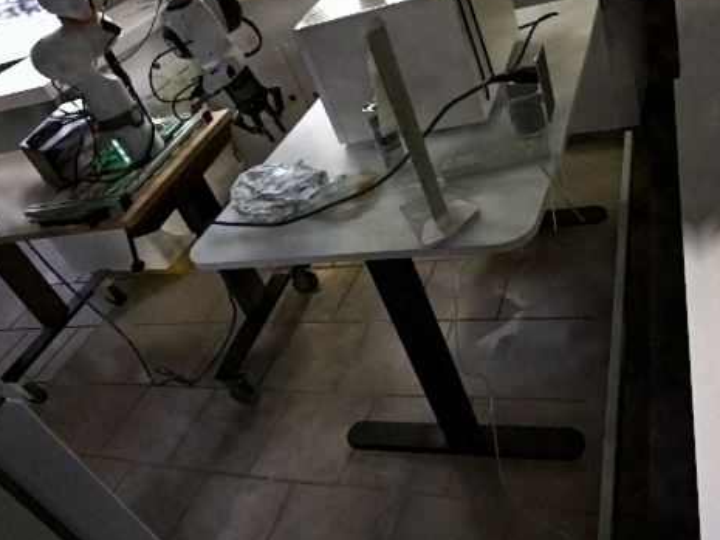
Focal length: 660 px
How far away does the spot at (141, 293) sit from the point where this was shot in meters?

3.03 m

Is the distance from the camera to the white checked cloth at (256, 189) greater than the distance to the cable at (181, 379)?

no

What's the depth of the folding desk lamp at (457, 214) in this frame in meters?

1.20 m

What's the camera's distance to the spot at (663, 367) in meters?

1.69 m

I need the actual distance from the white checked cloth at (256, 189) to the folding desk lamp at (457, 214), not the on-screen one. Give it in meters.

0.60 m

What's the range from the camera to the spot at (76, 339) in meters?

2.92 m

